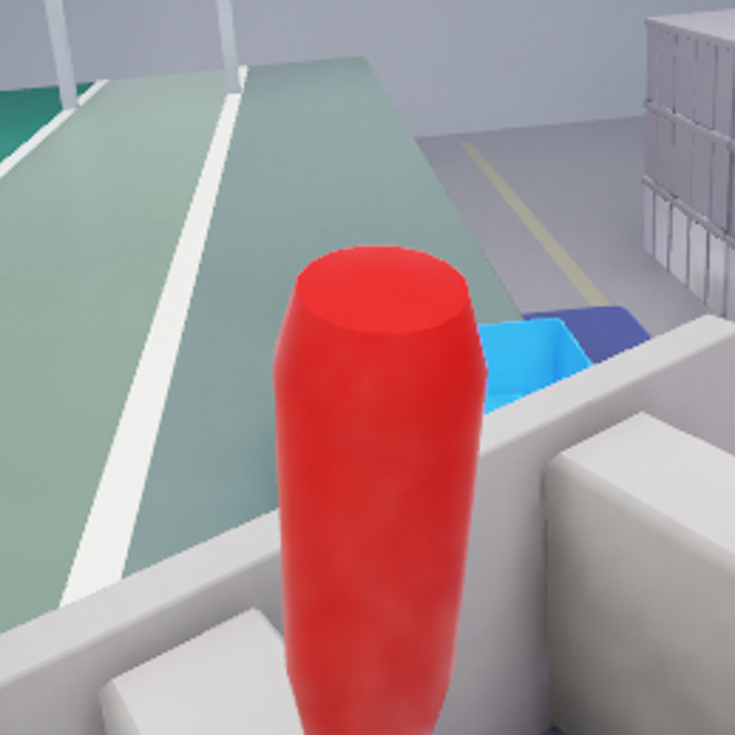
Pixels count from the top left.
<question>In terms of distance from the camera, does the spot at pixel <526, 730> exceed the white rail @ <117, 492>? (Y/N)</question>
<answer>N.</answer>
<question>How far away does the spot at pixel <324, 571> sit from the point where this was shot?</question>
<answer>About 8.1 centimetres.</answer>
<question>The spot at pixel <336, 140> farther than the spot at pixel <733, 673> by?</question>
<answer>About 172.3 centimetres.</answer>
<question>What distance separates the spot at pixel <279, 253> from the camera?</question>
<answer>About 130.7 centimetres.</answer>
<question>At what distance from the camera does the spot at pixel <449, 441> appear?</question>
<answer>About 7.3 centimetres.</answer>
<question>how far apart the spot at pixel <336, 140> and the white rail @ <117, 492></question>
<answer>About 126.3 centimetres.</answer>
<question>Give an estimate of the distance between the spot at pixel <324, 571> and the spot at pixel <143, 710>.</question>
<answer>About 8.3 centimetres.</answer>
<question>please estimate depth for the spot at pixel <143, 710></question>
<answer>About 14.9 centimetres.</answer>
